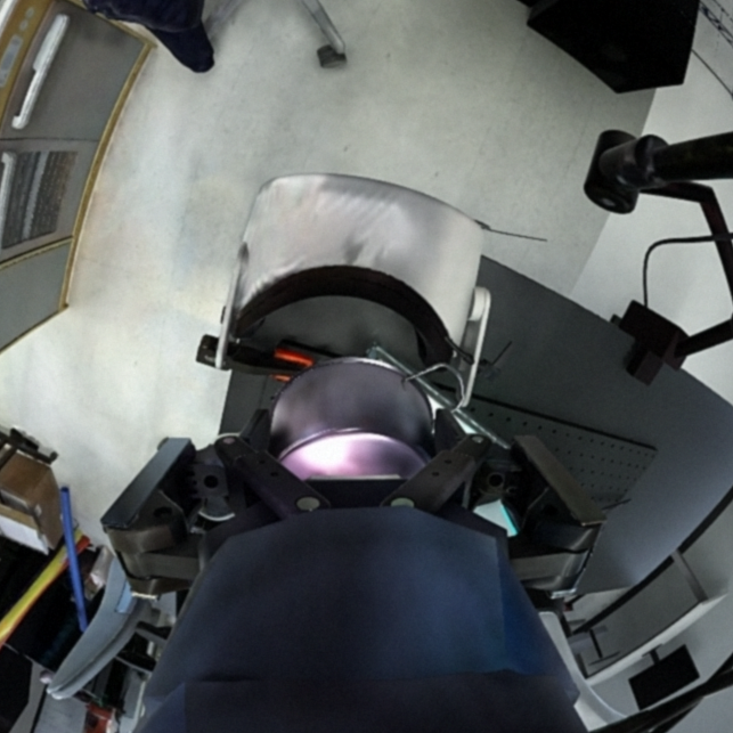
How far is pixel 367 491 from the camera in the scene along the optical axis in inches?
4.26

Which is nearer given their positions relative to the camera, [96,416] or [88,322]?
[88,322]

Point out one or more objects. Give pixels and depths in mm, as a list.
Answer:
- oven door [11, 227]: 531 mm
- cabinet door [81, 107]: 536 mm
- fridge door [8, 303]: 625 mm
- navy jacket [169, 3]: 240 mm

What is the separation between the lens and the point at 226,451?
0.404ft

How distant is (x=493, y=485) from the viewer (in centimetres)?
13.3

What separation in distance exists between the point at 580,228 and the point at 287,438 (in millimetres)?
1181

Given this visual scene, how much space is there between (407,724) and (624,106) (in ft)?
4.642

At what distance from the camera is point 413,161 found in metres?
0.874

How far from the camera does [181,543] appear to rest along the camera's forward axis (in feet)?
0.281

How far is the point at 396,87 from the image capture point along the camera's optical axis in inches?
30.40

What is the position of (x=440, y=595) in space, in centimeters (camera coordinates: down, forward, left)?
(3.0, 4.1, -1.0)

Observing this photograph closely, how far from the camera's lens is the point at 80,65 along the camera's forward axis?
0.436 meters

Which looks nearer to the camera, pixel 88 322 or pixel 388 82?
pixel 388 82

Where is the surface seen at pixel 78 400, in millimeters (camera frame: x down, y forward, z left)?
(142, 1144, 1128)

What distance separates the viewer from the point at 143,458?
1.291 metres

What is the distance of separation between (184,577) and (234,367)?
0.242m

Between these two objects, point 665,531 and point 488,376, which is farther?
point 665,531

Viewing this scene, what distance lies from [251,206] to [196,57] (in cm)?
43.5
